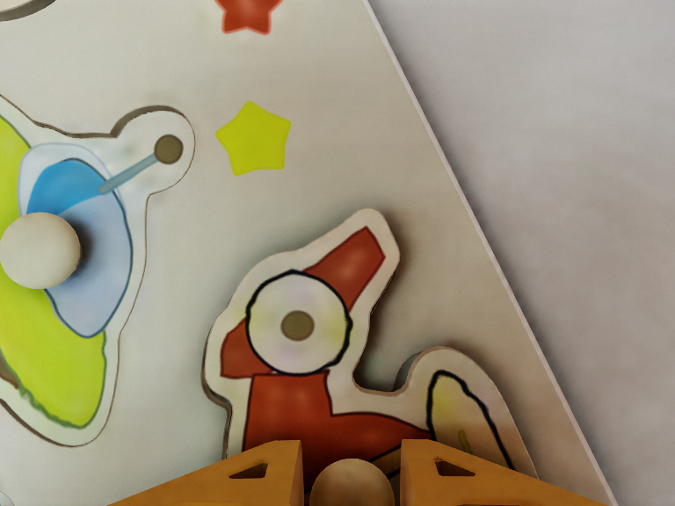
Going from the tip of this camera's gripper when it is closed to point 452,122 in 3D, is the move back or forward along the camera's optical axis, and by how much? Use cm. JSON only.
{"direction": "forward", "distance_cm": 2.1}

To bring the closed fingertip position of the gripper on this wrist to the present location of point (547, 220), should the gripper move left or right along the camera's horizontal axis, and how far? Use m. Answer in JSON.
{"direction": "right", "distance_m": 0.037}

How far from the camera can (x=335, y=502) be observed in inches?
3.42

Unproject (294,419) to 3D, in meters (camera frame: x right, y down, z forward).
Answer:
(-0.007, 0.027, 0.098)

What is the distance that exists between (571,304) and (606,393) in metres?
0.017

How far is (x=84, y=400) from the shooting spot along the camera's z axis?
104mm

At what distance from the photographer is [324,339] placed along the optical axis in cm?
9.9

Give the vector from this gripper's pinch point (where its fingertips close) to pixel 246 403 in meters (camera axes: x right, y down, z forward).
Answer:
(-0.017, -0.008, 0.004)

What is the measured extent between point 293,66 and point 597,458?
8.9 cm

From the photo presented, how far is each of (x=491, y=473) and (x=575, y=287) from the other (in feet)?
0.155

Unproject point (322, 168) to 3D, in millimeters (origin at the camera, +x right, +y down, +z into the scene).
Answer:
(-3, -15, 108)

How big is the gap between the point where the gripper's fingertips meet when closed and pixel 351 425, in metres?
0.006

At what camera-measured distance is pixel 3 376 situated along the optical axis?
104mm

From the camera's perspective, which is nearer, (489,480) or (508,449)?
(489,480)

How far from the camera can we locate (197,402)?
10.4 centimetres

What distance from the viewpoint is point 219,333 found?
0.099m

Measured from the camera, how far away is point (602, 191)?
0.372 feet

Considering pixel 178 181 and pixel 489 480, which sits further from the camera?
pixel 178 181

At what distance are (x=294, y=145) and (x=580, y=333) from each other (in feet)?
0.203

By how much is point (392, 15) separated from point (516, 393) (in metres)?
0.073

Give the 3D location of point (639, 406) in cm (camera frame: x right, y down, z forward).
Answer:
(5.4, 2.8, 11.0)

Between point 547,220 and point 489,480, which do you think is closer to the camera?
point 489,480

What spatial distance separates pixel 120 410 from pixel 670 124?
0.112m

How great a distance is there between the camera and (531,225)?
113 millimetres

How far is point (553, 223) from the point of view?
113 mm
